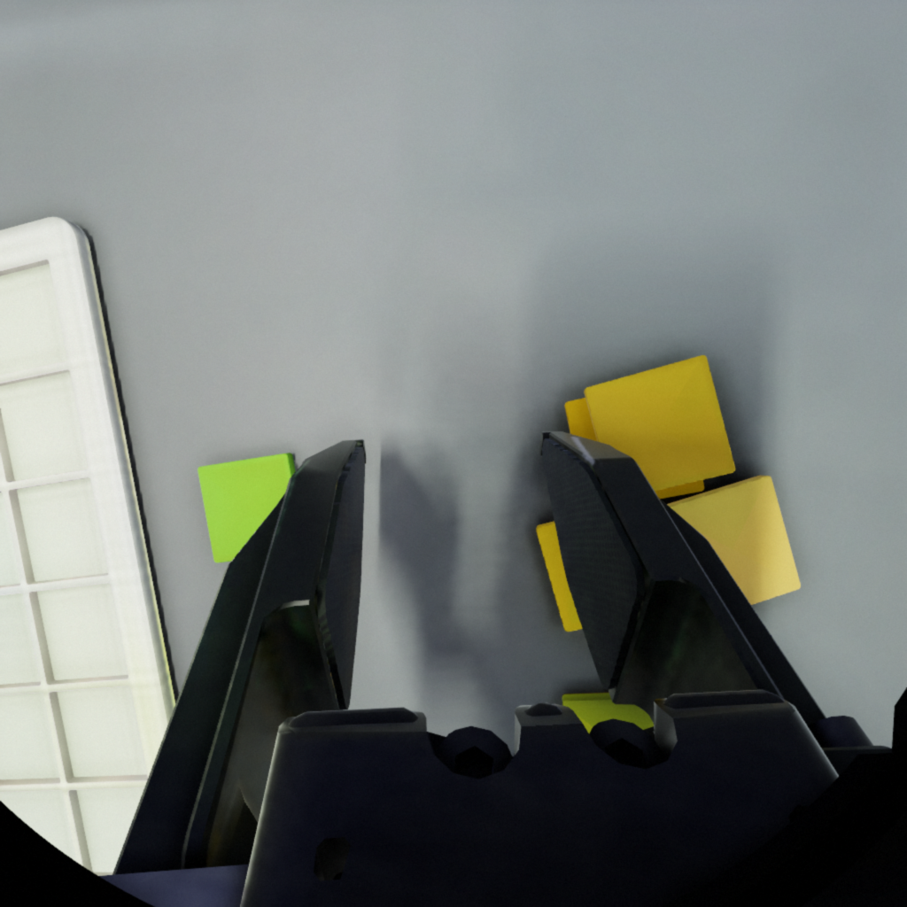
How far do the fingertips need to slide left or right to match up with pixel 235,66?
Left 0.052m.

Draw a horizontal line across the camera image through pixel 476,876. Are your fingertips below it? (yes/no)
No.

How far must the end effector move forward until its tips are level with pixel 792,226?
0.022m.

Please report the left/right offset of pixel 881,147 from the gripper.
Right 0.093m.

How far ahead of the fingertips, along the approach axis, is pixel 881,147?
0.026m.

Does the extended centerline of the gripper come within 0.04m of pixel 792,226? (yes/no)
No.

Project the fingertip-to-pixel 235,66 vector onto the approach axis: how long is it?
0.073m.

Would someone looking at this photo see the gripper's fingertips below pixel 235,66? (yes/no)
Yes.

